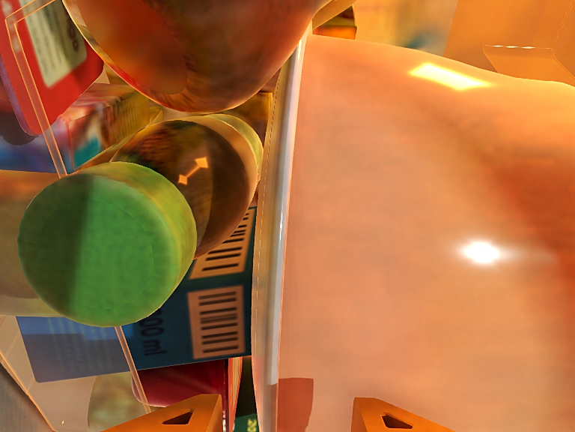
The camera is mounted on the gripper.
Question: Is the spot at pixel (244, 378) nearer the camera than the spot at pixel (341, 350), or is it the reverse?
A: the spot at pixel (341, 350) B: the spot at pixel (244, 378)
Answer: A

Question: How far away does the spot at pixel (161, 92) sit from the point where this was shot?
A: 0.20 m B: 0.10 m
Answer: B

Question: What is the distance between the camera and the spot at pixel (451, 382)?
A: 0.05 m B: 0.10 m C: 0.07 m
Answer: B

Question: distance camera the spot at pixel (546, 327)
A: 0.16 m B: 0.04 m C: 0.07 m D: 0.10 m
Answer: D

Question: what depth is the spot at pixel (555, 294) at
A: 0.10 m B: 0.06 m
Answer: A

